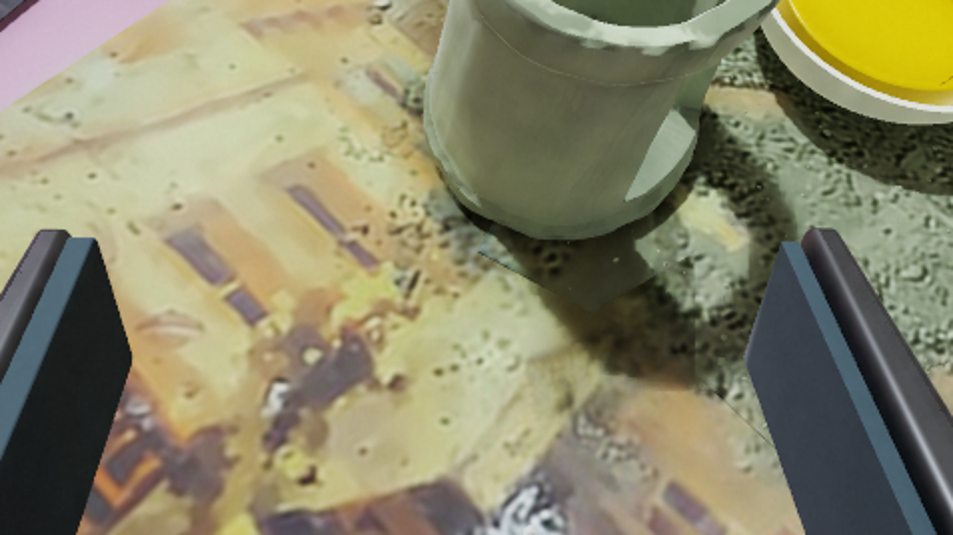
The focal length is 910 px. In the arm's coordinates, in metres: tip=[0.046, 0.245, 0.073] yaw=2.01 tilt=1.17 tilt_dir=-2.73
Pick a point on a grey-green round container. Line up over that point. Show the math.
Grey-green round container: pixel (560, 116)
Spot straight below the gripper: (400, 469)
Error right in the image ≈ 0.030 m
Error up in the image ≈ 0.061 m
Image right, in the arm's axes = (cos(yaw), sin(yaw)) = (cos(2.01), sin(2.01)) = (-0.425, 0.905)
Image up, in the arm's axes = (-sin(yaw), cos(yaw)) = (-0.905, -0.425)
Move = error right * image right + error up * image up = 0.030 * (-0.425, 0.905) + 0.061 * (-0.905, -0.425) = (-0.068, 0.001) m
New position = tip + move = (0.046, 0.245) + (-0.068, 0.001) = (-0.022, 0.246) m
Distance to move = sqrt((-0.068)^2 + 0.001^2) = 0.068 m
Lined up already (within 0.02 m)? 0.068 >= 0.02, so no
